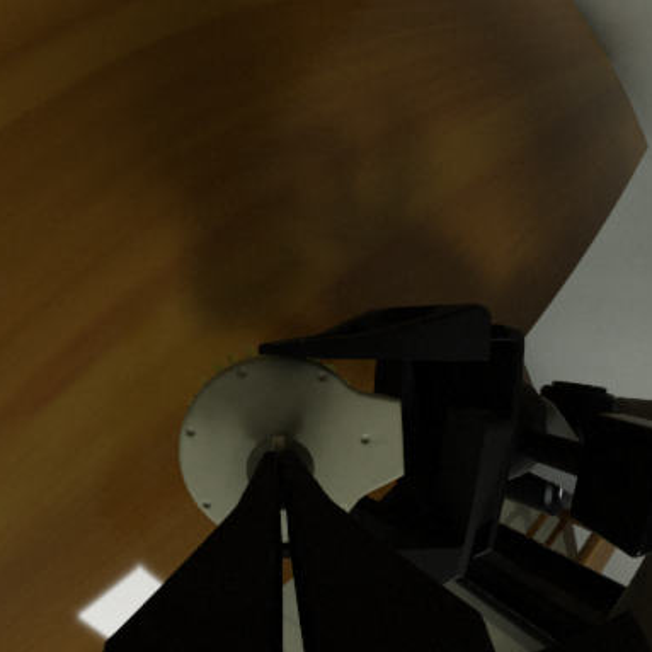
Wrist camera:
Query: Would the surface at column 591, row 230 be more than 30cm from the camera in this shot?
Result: yep
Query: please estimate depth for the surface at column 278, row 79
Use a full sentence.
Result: In this image, the depth of the surface at column 278, row 79 is roughly 24.5cm.
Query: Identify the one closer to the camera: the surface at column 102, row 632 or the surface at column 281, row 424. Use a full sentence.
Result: Of the surface at column 102, row 632 and the surface at column 281, row 424, the camera is closer to the surface at column 281, row 424.
